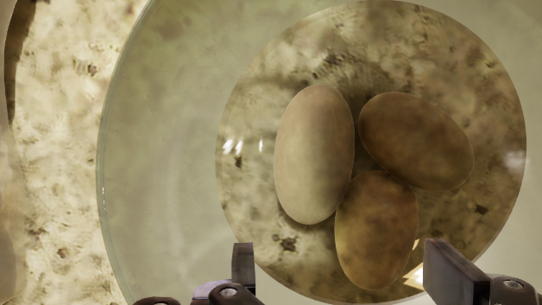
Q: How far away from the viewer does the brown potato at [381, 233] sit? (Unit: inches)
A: 9.5
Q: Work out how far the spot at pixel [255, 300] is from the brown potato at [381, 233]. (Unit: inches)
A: 5.9
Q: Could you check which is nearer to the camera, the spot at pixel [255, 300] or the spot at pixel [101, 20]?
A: spot at pixel [255, 300]
